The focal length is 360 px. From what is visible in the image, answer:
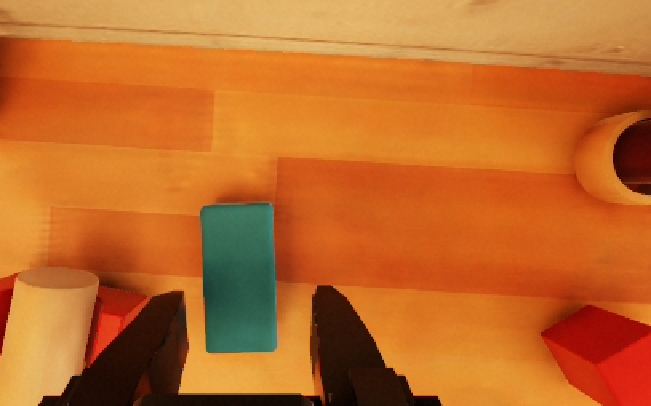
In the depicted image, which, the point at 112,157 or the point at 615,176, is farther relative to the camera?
the point at 615,176

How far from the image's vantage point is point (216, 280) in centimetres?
13.7

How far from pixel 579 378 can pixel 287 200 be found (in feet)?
0.497

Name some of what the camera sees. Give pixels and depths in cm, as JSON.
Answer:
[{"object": "red cube", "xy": [643, 386], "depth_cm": 16.4}, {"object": "blue block", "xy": [245, 294], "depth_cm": 13.9}, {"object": "tan ring", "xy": [597, 175], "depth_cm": 17.9}]

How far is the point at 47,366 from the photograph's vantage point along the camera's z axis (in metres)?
0.119

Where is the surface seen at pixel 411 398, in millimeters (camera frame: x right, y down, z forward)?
(20, 47, 91)

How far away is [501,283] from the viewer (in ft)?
0.615

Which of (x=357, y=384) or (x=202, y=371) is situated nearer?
(x=357, y=384)

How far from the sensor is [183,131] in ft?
0.524

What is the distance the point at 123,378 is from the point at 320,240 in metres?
0.106

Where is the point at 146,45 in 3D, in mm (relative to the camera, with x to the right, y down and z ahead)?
(-85, -74, 155)

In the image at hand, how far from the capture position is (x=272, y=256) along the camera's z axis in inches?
5.57

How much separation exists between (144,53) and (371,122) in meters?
0.112

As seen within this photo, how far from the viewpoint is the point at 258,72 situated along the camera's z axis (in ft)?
0.539

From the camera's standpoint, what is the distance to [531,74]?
186mm

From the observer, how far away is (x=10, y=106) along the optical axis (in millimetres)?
146

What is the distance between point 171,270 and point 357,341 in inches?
3.99

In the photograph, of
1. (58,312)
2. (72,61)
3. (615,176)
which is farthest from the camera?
(615,176)
